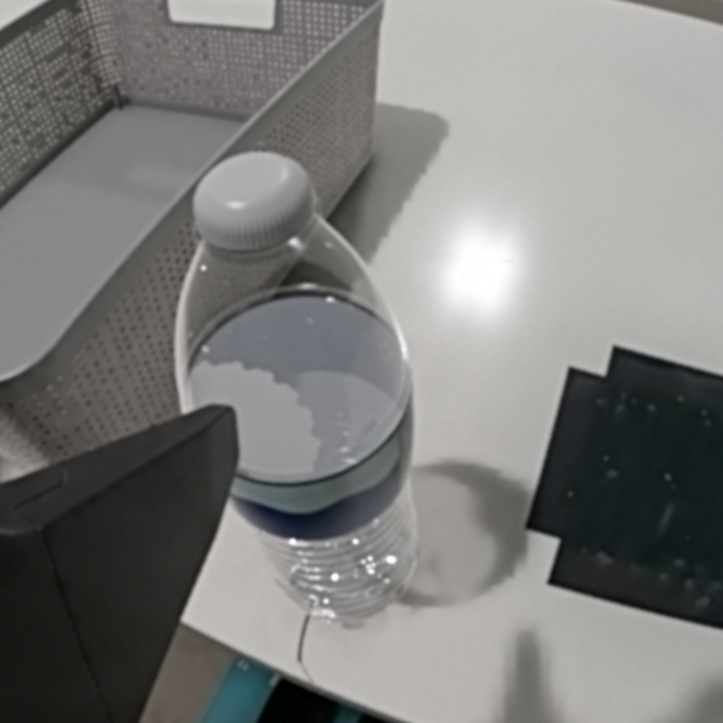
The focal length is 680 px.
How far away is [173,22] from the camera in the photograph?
1.585 ft

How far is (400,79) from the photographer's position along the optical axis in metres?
0.561

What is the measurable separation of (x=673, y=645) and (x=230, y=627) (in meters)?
0.192

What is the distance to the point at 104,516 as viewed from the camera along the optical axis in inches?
2.84

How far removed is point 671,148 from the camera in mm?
477

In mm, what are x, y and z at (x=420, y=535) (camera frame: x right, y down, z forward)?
(26, 79, 303)

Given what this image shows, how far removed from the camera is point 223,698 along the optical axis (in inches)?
34.48

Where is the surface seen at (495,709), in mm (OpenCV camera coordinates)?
(50, 143, 250)

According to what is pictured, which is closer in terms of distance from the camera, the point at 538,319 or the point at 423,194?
the point at 538,319

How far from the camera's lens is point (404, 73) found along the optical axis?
22.36 inches

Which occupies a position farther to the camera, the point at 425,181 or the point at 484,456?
the point at 425,181

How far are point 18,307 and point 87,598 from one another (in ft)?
1.306

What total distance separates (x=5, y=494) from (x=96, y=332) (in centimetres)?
18.8

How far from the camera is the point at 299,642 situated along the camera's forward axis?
27.6cm

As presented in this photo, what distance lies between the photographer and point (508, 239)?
42.1 cm

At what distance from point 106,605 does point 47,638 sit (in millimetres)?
11

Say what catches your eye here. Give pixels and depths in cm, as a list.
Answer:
- clear water bottle (340, 560): 21.9 cm
- grey container (41, 333): 39.4 cm

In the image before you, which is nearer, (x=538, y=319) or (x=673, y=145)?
(x=538, y=319)
